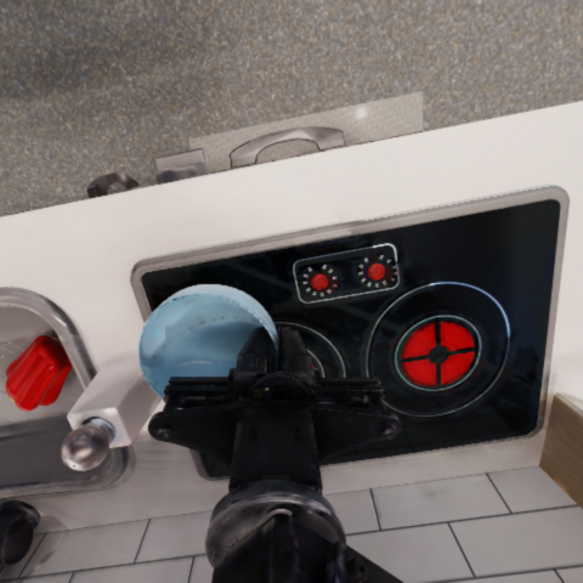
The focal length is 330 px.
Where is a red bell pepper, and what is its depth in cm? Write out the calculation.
Location: (44, 379)
Opposite edges: (20, 355), (59, 394)
Size in the image = √((59 - 20)² + (394 - 355)²) = 55 px
Actual size ≈ 4.9 cm
Distance = focal length × actual size / size in the image = 330 × 4.9 / 55 = 29.4 cm
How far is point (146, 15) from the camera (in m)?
0.639
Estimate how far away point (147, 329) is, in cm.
18.0
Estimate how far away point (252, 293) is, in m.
0.236
